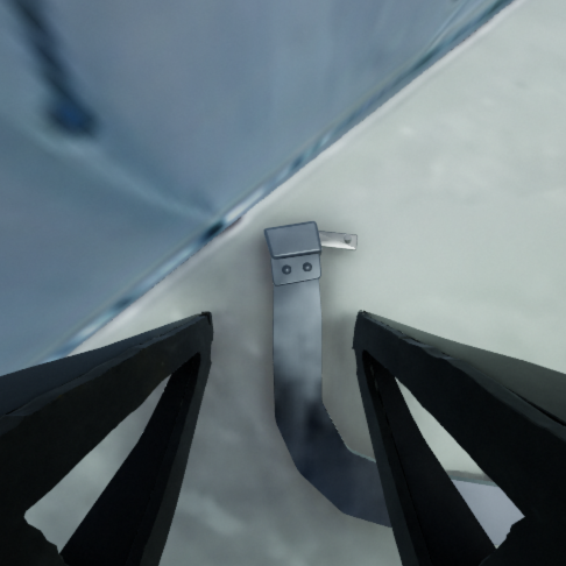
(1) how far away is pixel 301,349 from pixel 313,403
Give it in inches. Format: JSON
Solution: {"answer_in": 0.7}
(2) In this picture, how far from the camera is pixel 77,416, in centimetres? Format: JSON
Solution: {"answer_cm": 3.2}
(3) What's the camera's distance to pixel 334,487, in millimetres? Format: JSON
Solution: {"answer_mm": 82}
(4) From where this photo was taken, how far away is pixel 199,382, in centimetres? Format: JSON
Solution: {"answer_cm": 7.3}
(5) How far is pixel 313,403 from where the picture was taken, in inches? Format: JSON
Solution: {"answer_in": 3.4}
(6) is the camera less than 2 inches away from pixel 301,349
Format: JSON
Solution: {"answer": false}
